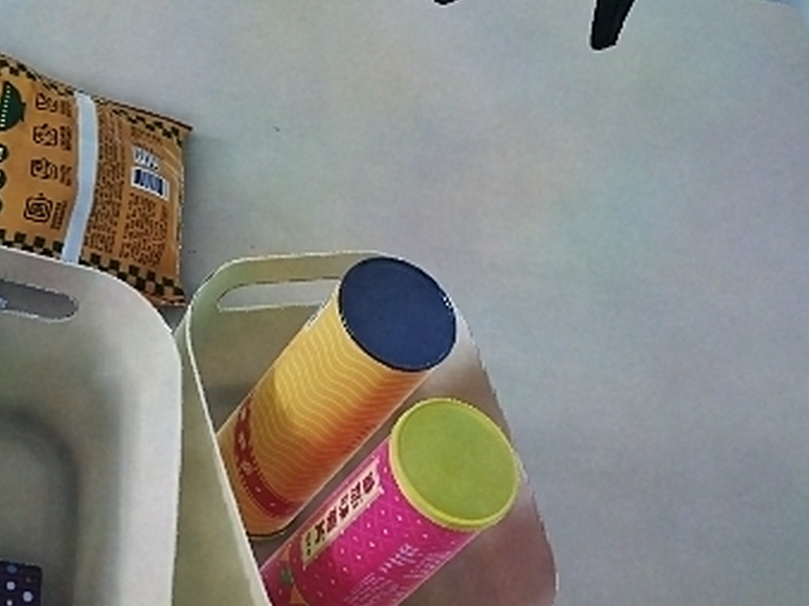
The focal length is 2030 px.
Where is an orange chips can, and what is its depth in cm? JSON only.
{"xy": [292, 449], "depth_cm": 110.1}
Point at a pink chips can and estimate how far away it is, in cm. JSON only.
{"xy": [380, 528], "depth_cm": 101.7}
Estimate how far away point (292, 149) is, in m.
1.36
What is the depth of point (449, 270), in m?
1.36
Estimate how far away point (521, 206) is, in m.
1.43
